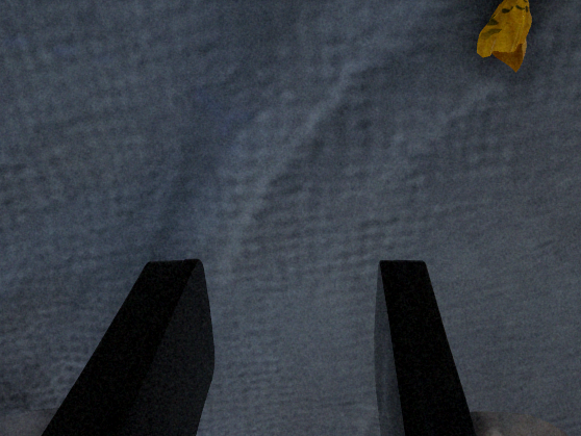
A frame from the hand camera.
| side offset from the gripper to the wrapped candy at <503, 28> | 4.4 centimetres to the right |
| the point at <22, 384> depth value | 17.6 centimetres |
| the point at <550, 234> sideways distance from gripper | 7.4 centimetres to the right |
| sideways offset of the point at <22, 384> from fingertips | 10.5 centimetres to the left |
| Wrist image vertical direction from the gripper axis for the wrapped candy at <503, 28> | up |
